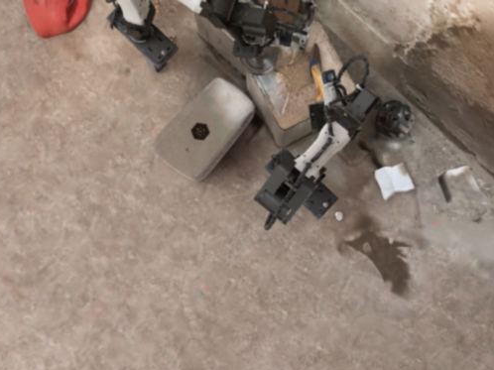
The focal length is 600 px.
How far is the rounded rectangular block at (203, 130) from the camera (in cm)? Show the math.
Real size ≈ 31.7 cm
Opposite edges: (171, 167), (239, 89)
Apparent size = √((239 - 171)² + (167 - 89)²) = 103 px
Distance from the camera = focal length · real size / apparent size = 600 · 31.7 / 103 = 184.7 cm
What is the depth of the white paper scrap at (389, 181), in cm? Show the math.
Real size ≈ 9.8 cm
Opposite edges: (378, 186), (407, 174)
Apparent size = √((407 - 378)² + (186 - 174)²) = 31 px
Distance from the camera = focal length · real size / apparent size = 600 · 9.8 / 31 = 189.7 cm
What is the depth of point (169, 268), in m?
1.910
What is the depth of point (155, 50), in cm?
167.4
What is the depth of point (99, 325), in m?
1.907
